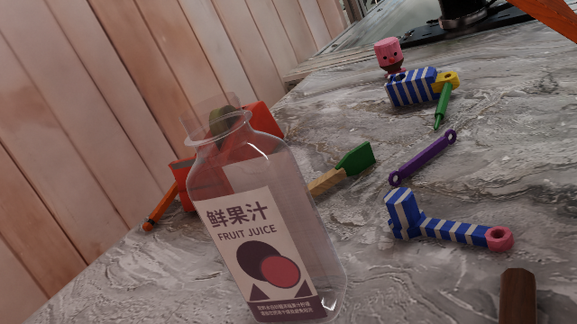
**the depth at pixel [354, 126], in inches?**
Its depth is about 21.8 in.

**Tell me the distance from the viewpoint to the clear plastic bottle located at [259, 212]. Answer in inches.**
10.3 in.

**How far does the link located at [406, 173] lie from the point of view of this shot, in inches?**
I'd say 15.9 in.

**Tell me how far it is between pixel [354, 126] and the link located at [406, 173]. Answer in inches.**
Close to 6.3 in.

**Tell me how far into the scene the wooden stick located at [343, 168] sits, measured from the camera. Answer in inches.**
17.1 in.

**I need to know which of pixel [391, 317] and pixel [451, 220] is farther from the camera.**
The farther one is pixel [451, 220].

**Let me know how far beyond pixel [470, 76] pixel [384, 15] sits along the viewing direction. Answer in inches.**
Looks like 17.9 in.

